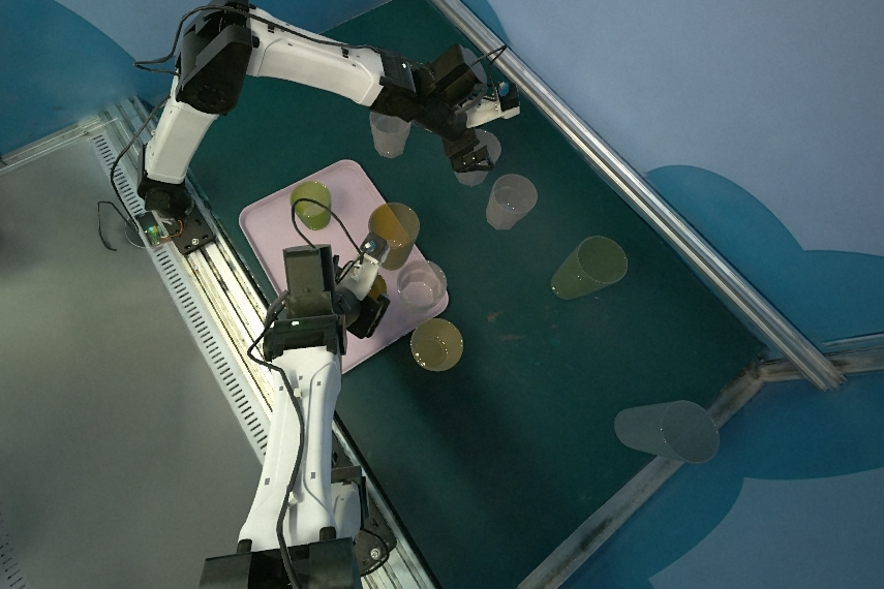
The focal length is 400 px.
> Judging by the image, how wide do you think the tall pale blue glass located at <680, 437> is? I need it in centimetres.
around 8.6 centimetres
> Ignore everything else; how wide is the tall green glass located at <590, 258>? I need it in centimetres.
around 8.2 centimetres
> open gripper how much for the amber glass located at <437, 340>? I need it in centimetres.
around 8.5 centimetres
> How distant is the amber glass located at <437, 340> from the clear glass located at <430, 288>? I need it in centimetres.
around 9.7 centimetres
> From this vantage point, how far off is the tall pale blue glass located at <680, 437>? I need it in centimetres.
around 62.8 centimetres
> Compute the real length of the tall green glass located at <590, 258>. I need it in centimetres.
around 14.2 centimetres
> How far back from the lens is the clear glass located at <430, 288>? I need it in centimetres.
around 75.7 centimetres
